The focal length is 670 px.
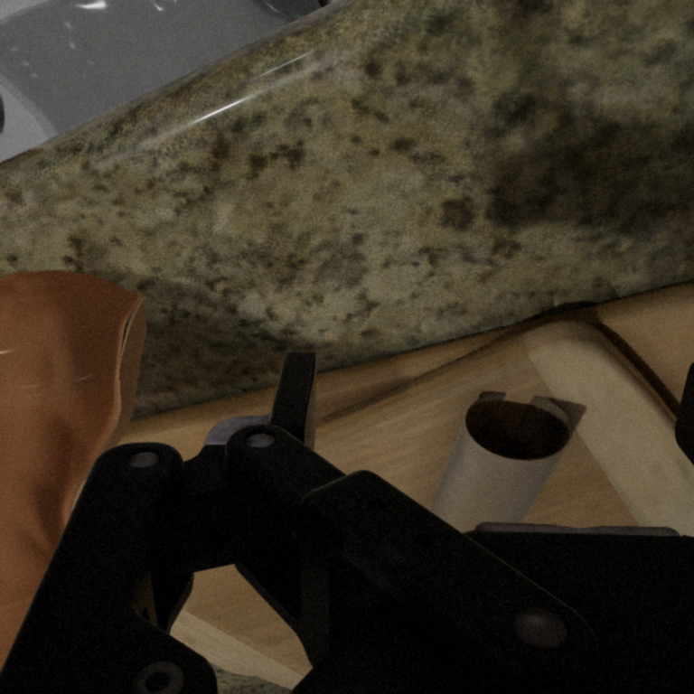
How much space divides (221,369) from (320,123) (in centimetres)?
14.0

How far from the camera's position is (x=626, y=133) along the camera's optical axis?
24.6 cm

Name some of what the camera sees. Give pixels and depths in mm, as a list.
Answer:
- brown cardboard container (471, 489): 286 mm

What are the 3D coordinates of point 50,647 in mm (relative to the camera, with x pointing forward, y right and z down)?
(75, -33, 34)

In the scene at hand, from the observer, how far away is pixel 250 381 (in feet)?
1.12

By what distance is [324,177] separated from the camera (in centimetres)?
26.0

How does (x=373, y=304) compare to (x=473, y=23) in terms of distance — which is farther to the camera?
(x=373, y=304)

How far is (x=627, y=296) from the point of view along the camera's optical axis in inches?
11.78

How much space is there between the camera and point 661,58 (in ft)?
0.74

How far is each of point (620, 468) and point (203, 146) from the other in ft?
0.81

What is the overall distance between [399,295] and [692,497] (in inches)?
7.55

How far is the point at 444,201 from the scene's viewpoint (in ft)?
0.88

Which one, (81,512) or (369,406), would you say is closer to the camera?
(81,512)

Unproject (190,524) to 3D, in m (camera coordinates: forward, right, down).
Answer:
(0.109, -0.026, 0.029)

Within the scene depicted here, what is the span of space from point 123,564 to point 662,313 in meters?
0.26

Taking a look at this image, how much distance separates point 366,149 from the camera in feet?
0.83

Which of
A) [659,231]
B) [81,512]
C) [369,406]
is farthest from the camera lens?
[369,406]

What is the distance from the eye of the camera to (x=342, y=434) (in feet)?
1.04
